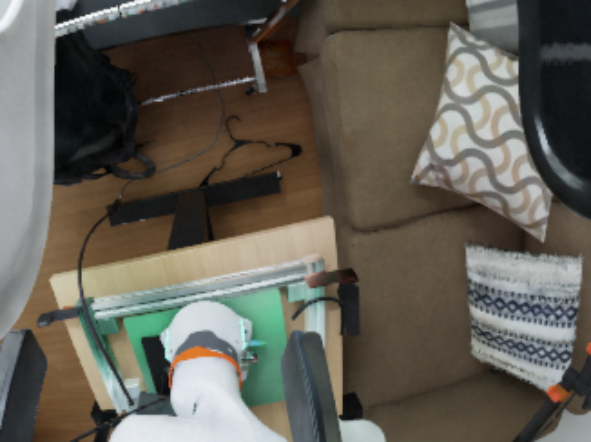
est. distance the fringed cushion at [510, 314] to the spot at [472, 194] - 415 mm.
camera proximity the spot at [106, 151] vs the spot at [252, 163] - The spot at [106, 151].
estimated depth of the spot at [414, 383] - 1402 mm.
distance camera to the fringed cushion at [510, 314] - 1131 mm.
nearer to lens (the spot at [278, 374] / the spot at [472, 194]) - The spot at [278, 374].
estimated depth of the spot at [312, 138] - 1512 mm.
